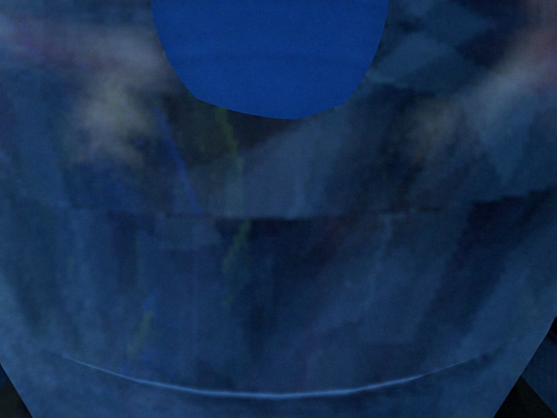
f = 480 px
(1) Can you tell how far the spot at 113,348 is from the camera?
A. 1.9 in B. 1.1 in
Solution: B
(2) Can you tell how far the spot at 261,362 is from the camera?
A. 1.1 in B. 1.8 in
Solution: A
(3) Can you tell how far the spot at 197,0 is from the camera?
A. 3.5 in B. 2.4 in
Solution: A
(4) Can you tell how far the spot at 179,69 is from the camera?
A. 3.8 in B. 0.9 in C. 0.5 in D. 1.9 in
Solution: A
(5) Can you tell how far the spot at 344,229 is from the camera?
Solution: 0.8 in
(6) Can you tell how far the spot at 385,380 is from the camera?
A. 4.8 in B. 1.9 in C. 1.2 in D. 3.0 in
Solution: C
